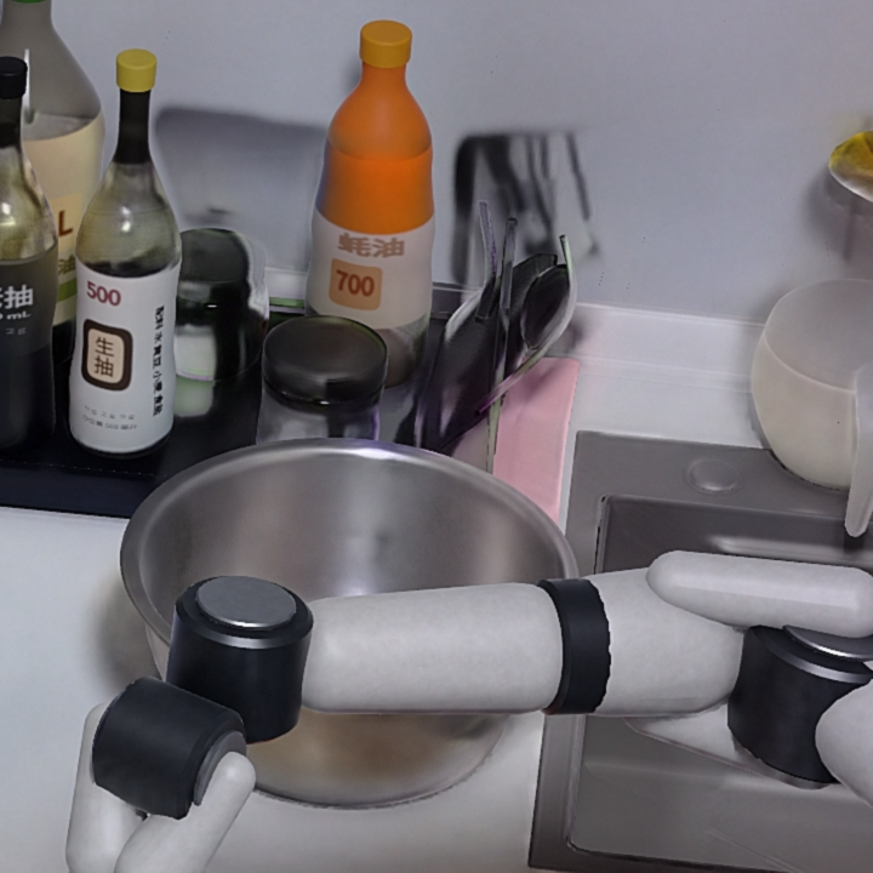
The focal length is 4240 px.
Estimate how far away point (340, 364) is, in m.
2.58
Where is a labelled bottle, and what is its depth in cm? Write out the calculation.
Position in the image: (106, 424)
Endpoints: (76, 271), (179, 275)
Span in the image = sqrt((179 - 76)^2 + (275 - 271)^2) = 103 px
Actual span ≈ 6.2 cm
Depth = focal length * actual span / span in the image = 4240 * 6.2 / 103 = 255.2 cm
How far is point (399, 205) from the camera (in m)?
2.62
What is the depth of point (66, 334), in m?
2.69
